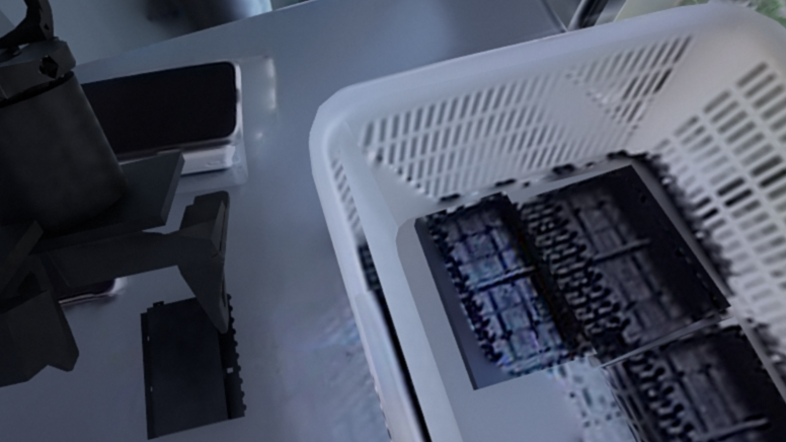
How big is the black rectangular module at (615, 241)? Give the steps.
True span ≈ 12.4 cm
Edge pixels: (584, 179), (662, 337)
Span in pixels = √((662 - 584)² + (337 - 179)²) = 176 px
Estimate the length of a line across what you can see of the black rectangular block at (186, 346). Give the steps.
True span ≈ 9.0 cm
Edge pixels: (180, 300), (197, 427)
Span in pixels = √((197 - 180)² + (427 - 300)²) = 128 px
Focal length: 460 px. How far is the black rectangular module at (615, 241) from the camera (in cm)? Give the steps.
Depth = focal length × true span / span in pixels = 460 × 12.4 / 176 = 32.4 cm
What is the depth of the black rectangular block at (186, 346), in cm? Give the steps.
Depth = focal length × true span / span in pixels = 460 × 9.0 / 128 = 32.3 cm
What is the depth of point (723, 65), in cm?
29.4
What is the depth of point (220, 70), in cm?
36.8
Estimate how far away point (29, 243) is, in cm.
17.0
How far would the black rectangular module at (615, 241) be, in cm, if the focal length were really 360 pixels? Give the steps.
Depth = focal length × true span / span in pixels = 360 × 12.4 / 176 = 25.4 cm
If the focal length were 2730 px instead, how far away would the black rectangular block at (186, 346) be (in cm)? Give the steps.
Depth = focal length × true span / span in pixels = 2730 × 9.0 / 128 = 192.0 cm
